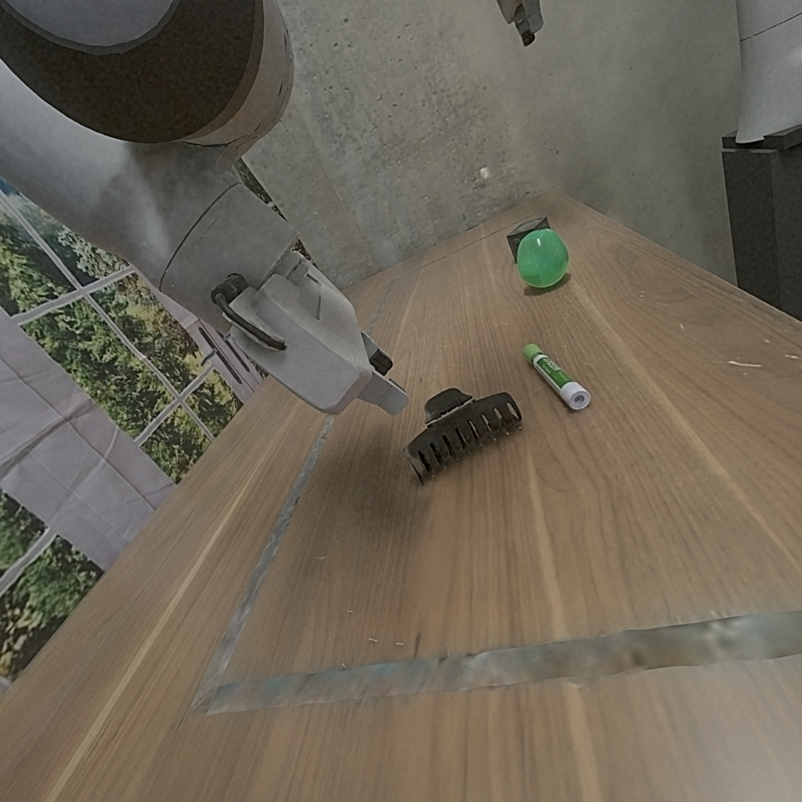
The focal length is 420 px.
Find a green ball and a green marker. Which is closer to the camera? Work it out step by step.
Green ball: at (551, 251), depth ≈ 56.2 cm
Green marker: at (562, 388), depth ≈ 36.0 cm
Compare the depths: 36.0 < 56.2
Closer: green marker
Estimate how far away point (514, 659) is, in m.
0.215
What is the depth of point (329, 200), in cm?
130.5
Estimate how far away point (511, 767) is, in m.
0.180
